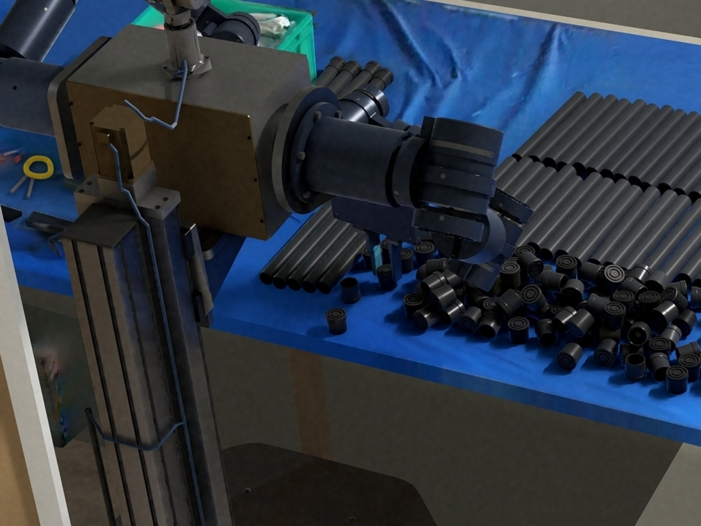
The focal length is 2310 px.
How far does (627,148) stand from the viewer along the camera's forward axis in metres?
3.861

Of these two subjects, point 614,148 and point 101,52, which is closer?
point 101,52

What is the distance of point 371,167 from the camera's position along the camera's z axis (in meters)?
3.053

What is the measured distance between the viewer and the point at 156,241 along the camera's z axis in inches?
121.37

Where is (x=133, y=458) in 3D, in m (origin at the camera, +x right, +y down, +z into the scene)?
(-0.304, 0.273, 3.236)

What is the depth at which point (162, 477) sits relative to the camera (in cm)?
324.8

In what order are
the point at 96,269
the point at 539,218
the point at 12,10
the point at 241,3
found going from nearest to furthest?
1. the point at 96,269
2. the point at 12,10
3. the point at 539,218
4. the point at 241,3

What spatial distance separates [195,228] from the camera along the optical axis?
10.234 ft

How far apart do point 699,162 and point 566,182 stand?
8.73 inches

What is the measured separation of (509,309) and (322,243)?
0.380 m

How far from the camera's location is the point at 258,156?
309.3cm

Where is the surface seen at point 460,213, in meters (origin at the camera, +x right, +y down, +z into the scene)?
(0.144, -0.064, 3.017)

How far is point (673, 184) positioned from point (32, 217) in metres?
1.067

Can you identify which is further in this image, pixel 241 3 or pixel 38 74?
pixel 241 3

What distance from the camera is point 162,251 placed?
10.130 ft

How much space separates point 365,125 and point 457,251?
219 millimetres

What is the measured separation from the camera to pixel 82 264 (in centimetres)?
305.4
